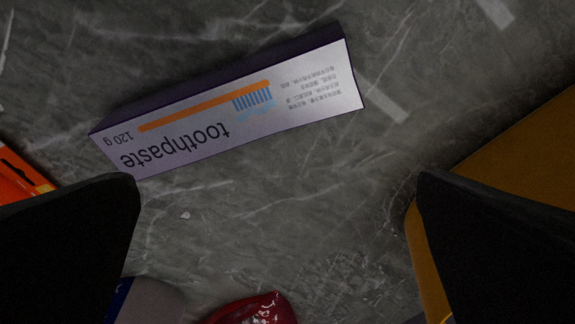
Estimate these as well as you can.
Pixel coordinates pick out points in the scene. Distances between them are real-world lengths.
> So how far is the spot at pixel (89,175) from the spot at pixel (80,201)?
26.0 cm.
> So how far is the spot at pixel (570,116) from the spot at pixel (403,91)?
11.5 cm.
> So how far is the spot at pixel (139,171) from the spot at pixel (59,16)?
11.7 cm.
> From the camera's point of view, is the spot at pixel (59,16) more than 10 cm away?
Yes.
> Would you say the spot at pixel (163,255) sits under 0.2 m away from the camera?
No.
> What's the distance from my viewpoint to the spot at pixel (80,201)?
6.5 cm.
